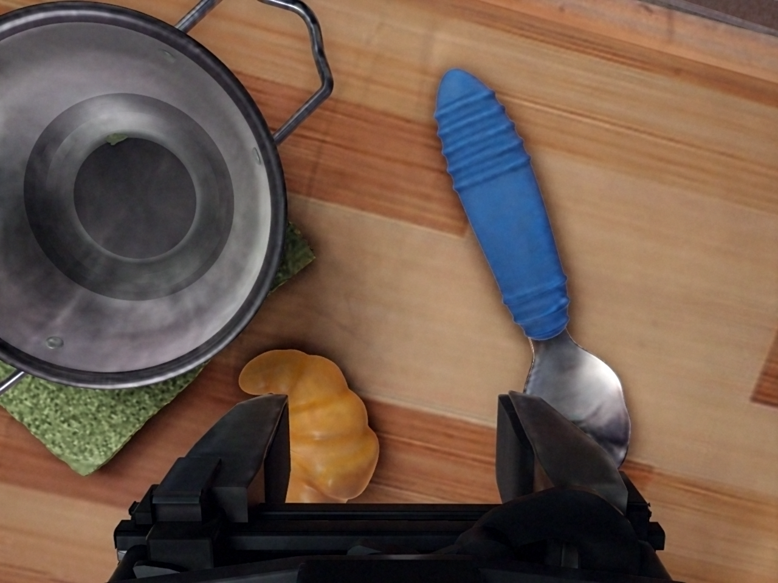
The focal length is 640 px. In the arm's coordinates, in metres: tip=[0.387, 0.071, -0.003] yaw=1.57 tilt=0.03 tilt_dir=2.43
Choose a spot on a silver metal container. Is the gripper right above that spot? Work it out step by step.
Silver metal container: at (173, 290)
Spot straight below the gripper: (386, 366)
Gap right in the picture ≈ -0.064 m
Gap up in the picture ≈ 0.029 m
Picture right, in the arm's axes = (cos(yaw), sin(yaw)) = (cos(1.57), sin(1.57)) = (0.001, 1.000)
Picture up, in the arm's axes = (-sin(yaw), cos(yaw)) = (-1.000, 0.001)
Move = gap right × picture right + gap up × picture up = -0.064 × (0.001, 1.000) + 0.029 × (-1.000, 0.001) = (-0.029, -0.064) m
Goal = tip + move = (0.387, 0.071) + (-0.029, -0.064) = (0.358, 0.007) m
Distance to move = √((-0.029)² + (-0.064)²) = 0.070 m
Lined up (within 0.02 m)? 0.070 ≥ 0.02, so no
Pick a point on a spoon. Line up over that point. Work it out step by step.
Spoon: at (498, 148)
Spot straight below the gripper: (386, 366)
Gap right in the picture ≈ 0.032 m
Gap up in the picture ≈ 0.071 m
Picture right, in the arm's axes = (cos(yaw), sin(yaw)) = (cos(1.57), sin(1.57)) = (0.001, 1.000)
Picture up, in the arm's axes = (-sin(yaw), cos(yaw)) = (-1.000, 0.001)
Move = gap right × picture right + gap up × picture up = 0.032 × (0.001, 1.000) + 0.071 × (-1.000, 0.001) = (-0.071, 0.032) m
Goal = tip + move = (0.387, 0.071) + (-0.071, 0.032) = (0.316, 0.103) m
Distance to move = √((-0.071)² + 0.032²) = 0.078 m
Lined up before moving (within 0.02 m)? 0.078 ≥ 0.02, so no
